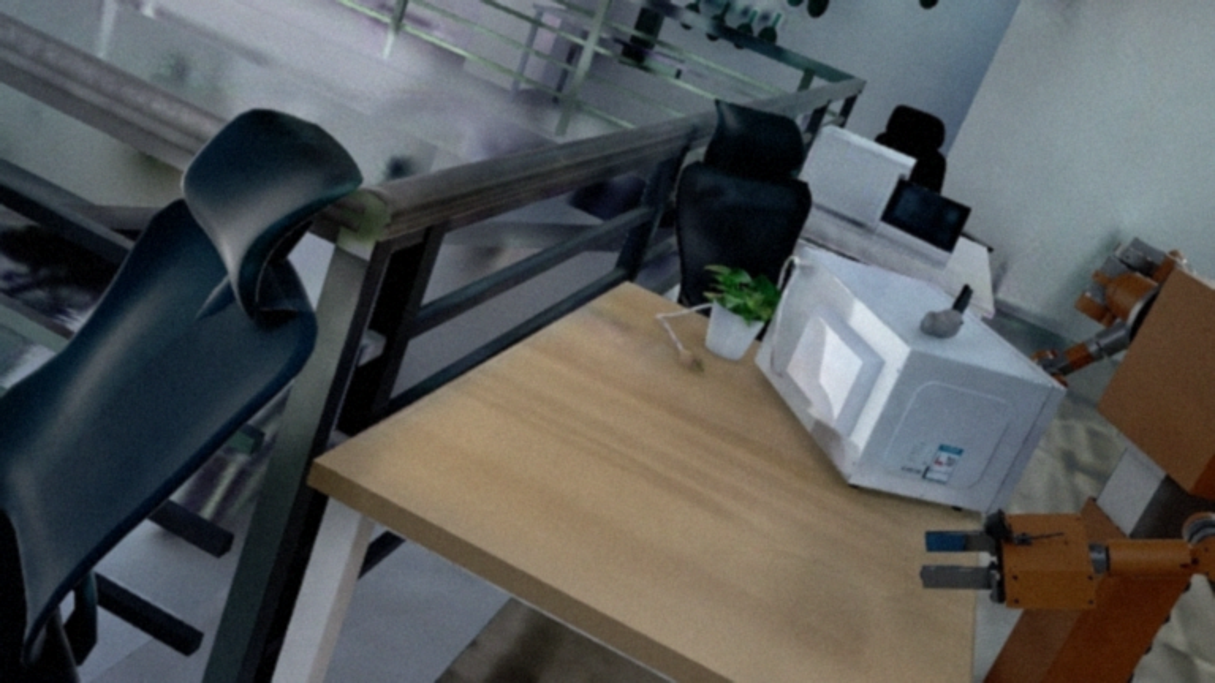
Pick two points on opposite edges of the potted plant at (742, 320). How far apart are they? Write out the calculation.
Real span ≈ 16.7 cm
Edge pixels: (742, 270), (742, 355)
Span in the image = 355 - 270 = 85 px
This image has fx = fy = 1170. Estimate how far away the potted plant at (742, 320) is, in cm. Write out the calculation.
Depth = focal length · real span / span in the image = 1170 · 16.7 / 85 = 229.9 cm
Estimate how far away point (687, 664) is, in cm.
130.0
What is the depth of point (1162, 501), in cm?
173.7
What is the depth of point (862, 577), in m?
1.629
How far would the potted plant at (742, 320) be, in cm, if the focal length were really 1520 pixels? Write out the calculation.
Depth = focal length · real span / span in the image = 1520 · 16.7 / 85 = 298.6 cm
